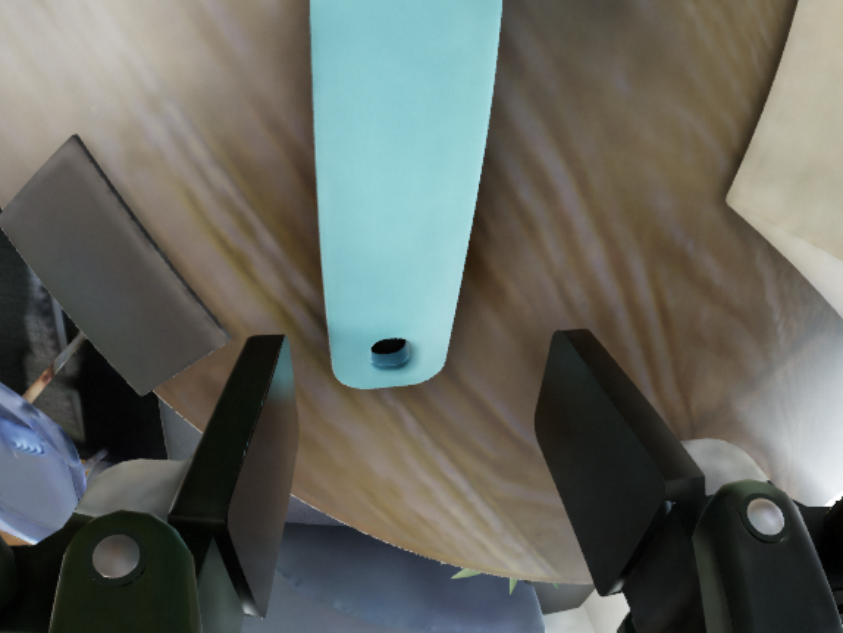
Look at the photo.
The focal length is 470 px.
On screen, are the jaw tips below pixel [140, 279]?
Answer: Yes.
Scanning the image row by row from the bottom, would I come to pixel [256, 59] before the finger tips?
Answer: No.
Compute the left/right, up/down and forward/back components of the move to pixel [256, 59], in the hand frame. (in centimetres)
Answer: Left 2.7 centimeters / up 5.3 centimeters / forward 1.4 centimeters.
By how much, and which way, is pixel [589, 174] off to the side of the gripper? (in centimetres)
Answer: Right 3.5 centimeters.
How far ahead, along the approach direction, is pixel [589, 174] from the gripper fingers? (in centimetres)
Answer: 2.0 centimeters.
